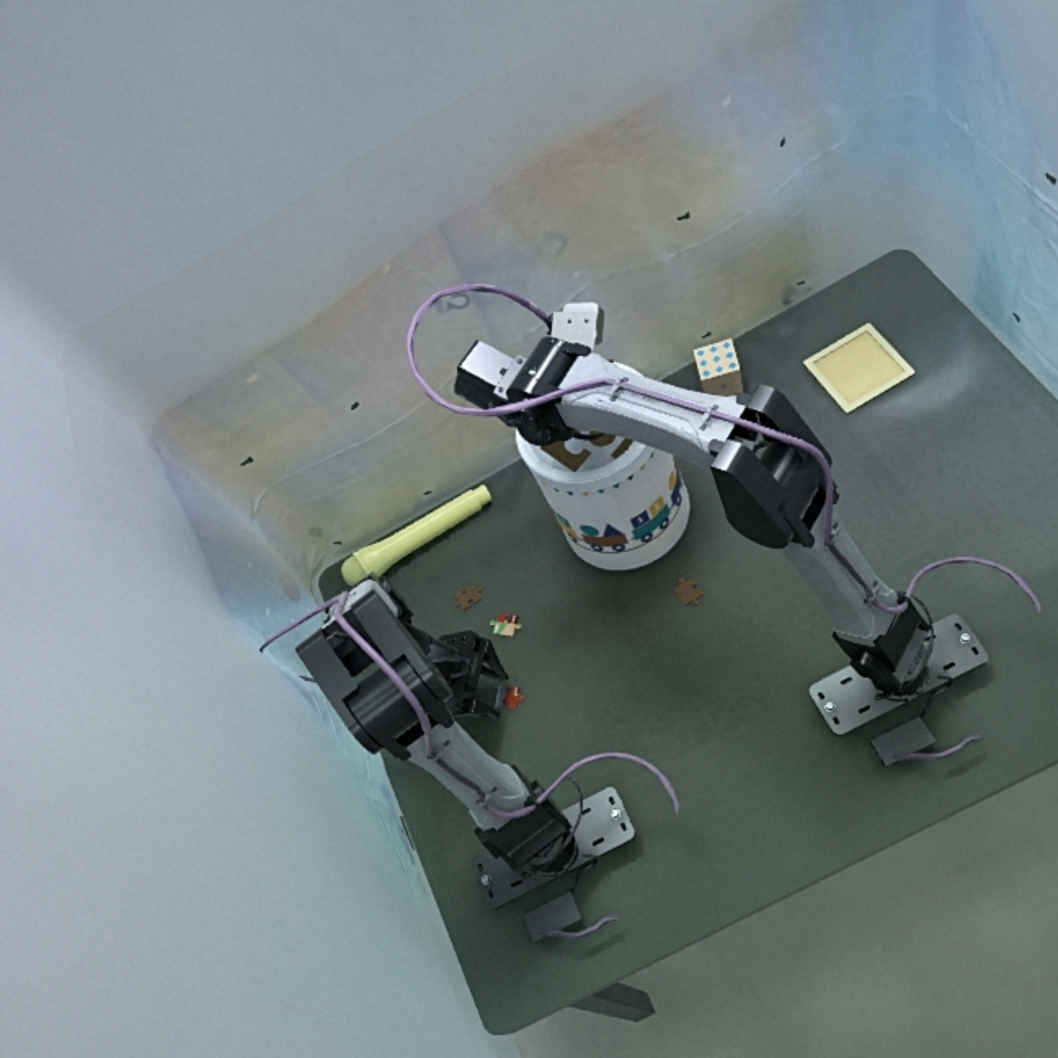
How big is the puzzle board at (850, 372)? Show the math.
True span ~ 11.0 cm
Opposite edges: (824, 388), (892, 348)
Span in the image = sqrt((892 - 824)**2 + (388 - 348)**2) = 79 px
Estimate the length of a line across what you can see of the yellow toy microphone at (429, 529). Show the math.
True span ~ 24.5 cm
Opposite edges: (343, 577), (491, 496)
Span in the image = sqrt((491 - 343)**2 + (577 - 496)**2) = 169 px
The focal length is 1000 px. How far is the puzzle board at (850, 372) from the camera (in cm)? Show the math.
Depth = focal length * true span / span in the image = 1000 * 11.0 / 79 = 139.2 cm
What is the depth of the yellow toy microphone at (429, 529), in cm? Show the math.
Depth = focal length * true span / span in the image = 1000 * 24.5 / 169 = 145.0 cm
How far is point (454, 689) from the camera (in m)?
1.230
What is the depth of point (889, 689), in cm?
114.5
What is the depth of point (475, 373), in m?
1.022
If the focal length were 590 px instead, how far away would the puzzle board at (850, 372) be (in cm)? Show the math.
Depth = focal length * true span / span in the image = 590 * 11.0 / 79 = 82.2 cm
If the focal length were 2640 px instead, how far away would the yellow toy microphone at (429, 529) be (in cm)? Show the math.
Depth = focal length * true span / span in the image = 2640 * 24.5 / 169 = 382.7 cm
